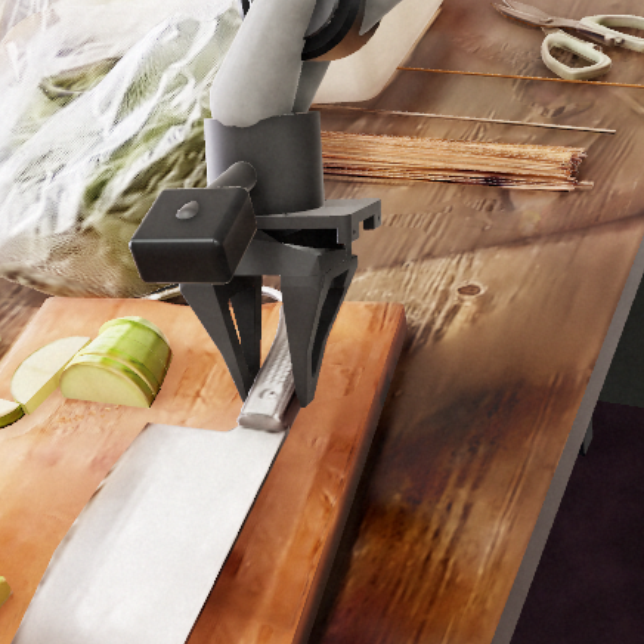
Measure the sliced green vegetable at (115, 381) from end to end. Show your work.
Physical size: about 5.5 cm
Edge pixels: (60, 374), (147, 385)
Size in the image = sqrt((147 - 60)^2 + (385 - 374)^2) = 88 px
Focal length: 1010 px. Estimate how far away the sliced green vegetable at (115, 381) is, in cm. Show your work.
Distance from the camera = focal length * physical size / size in the image = 1010 * 5.5 / 88 = 63.1 cm
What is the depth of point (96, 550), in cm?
47.7
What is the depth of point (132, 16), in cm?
83.8
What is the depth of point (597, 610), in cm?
127.4
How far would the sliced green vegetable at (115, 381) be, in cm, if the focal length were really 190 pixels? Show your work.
Distance from the camera = focal length * physical size / size in the image = 190 * 5.5 / 88 = 11.9 cm
